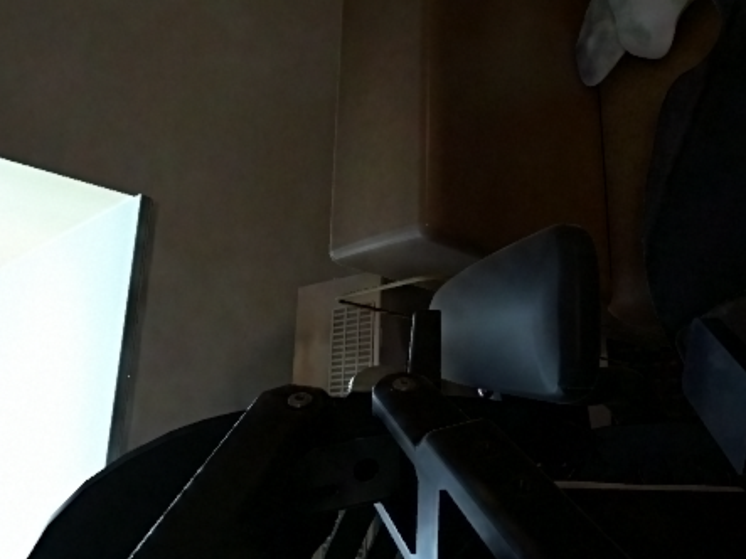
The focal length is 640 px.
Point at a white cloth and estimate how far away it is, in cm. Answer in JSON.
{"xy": [600, 44], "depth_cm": 60.9}
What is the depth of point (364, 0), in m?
0.51
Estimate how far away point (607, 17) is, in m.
0.60
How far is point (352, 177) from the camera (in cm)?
47.1
